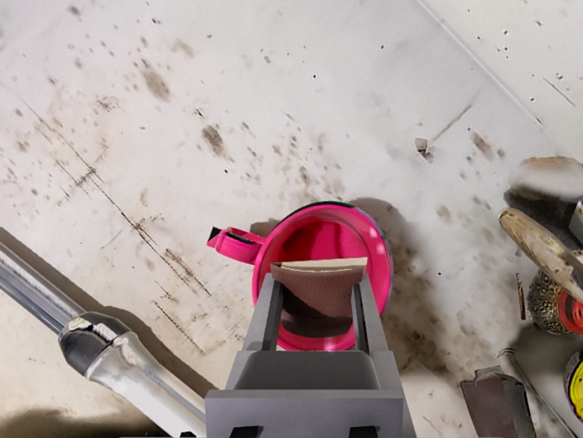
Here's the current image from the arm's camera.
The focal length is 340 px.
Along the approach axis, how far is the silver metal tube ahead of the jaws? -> 2.9 inches
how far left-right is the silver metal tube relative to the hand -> 7.6 inches to the left
